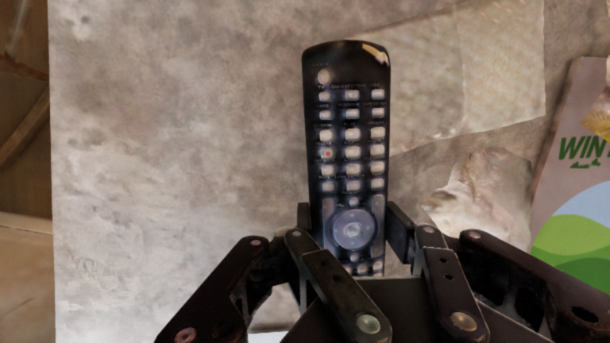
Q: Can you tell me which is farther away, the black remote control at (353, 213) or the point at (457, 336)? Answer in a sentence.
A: Given the black remote control at (353, 213) and the point at (457, 336), the farther one from the lens is the black remote control at (353, 213).
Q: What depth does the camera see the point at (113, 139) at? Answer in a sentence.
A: The point at (113, 139) lies at roughly 6.9 inches from the camera.
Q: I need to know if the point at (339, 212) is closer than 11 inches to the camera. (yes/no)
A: Yes
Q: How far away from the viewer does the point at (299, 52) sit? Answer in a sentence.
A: Seen from the camera, the point at (299, 52) lies at a depth of 6.5 inches.
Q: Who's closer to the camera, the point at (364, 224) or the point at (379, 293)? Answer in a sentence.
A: In the comparison between the point at (364, 224) and the point at (379, 293), the closer to the camera is the point at (379, 293).
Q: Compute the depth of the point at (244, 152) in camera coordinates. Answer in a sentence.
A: The range from the camera to the point at (244, 152) is 7.2 inches.
